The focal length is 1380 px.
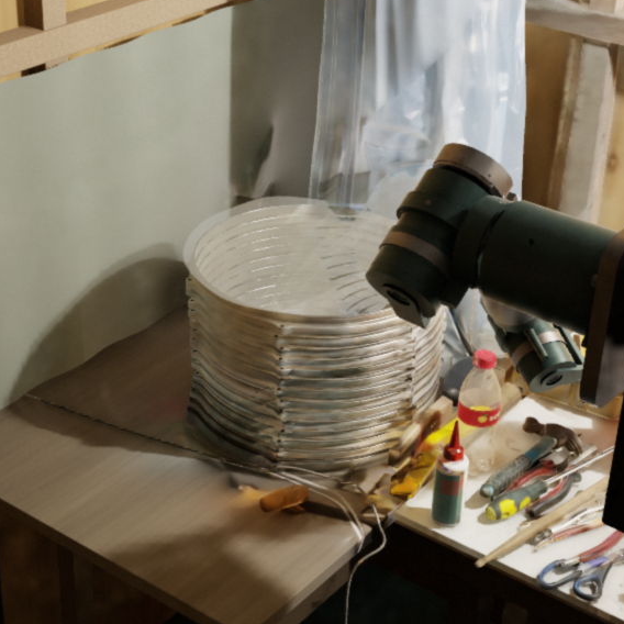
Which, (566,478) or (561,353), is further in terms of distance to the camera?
(566,478)

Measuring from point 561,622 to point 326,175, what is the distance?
2.714 feet

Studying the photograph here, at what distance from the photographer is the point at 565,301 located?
45.40 inches

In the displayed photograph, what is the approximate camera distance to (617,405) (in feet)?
6.787

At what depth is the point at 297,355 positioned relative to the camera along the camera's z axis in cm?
187.2

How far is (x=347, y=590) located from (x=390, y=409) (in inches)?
10.88

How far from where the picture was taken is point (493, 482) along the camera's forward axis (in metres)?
1.883

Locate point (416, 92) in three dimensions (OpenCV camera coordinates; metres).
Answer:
(0.158, -0.330, 2.080)

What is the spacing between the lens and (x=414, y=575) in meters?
2.894

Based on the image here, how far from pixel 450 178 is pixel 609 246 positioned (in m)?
0.205

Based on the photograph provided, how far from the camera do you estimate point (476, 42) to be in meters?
2.066

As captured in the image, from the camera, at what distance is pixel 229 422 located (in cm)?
198.1

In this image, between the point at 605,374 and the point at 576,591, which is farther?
the point at 576,591

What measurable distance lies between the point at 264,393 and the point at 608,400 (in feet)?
2.727

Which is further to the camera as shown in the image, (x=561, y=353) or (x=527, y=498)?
(x=527, y=498)

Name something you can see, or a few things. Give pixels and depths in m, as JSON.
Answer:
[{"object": "red handled pliers", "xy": [599, 550], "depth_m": 1.792}, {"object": "metal ring", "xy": [230, 410], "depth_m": 1.977}, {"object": "clear bottle", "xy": [476, 400], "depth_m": 1.887}]

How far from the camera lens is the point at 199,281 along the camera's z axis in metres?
1.945

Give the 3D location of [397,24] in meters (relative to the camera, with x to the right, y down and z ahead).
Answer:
(0.127, -0.427, 2.051)
